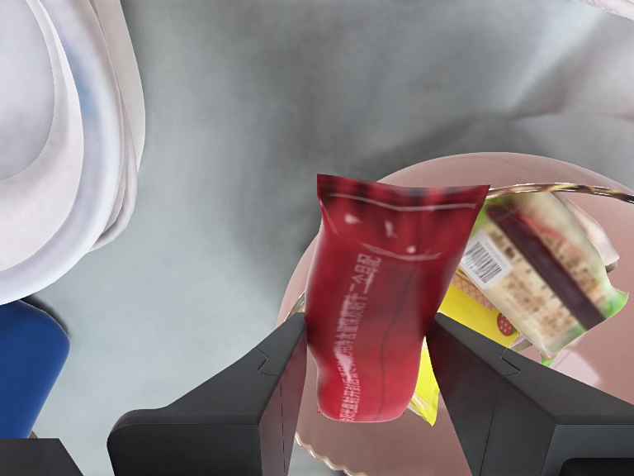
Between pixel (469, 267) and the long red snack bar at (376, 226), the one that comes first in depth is the long red snack bar at (376, 226).
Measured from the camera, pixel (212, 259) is 304 mm away.
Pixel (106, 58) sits 173 mm from the camera.
